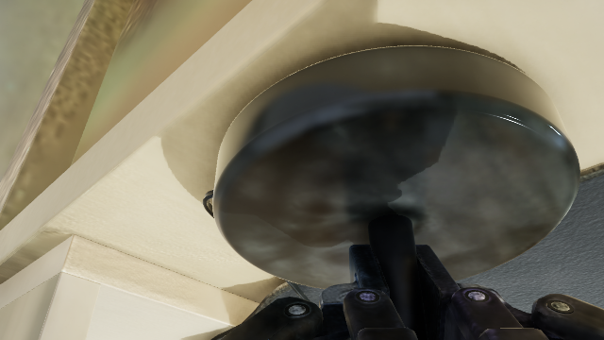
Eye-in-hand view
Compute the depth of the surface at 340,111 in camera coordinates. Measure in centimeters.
12.2
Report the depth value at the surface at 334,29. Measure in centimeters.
13.0
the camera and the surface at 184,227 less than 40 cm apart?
Yep.
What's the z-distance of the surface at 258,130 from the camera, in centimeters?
13.4
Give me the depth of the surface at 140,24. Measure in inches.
16.8
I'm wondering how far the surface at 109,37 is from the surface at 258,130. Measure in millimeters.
385
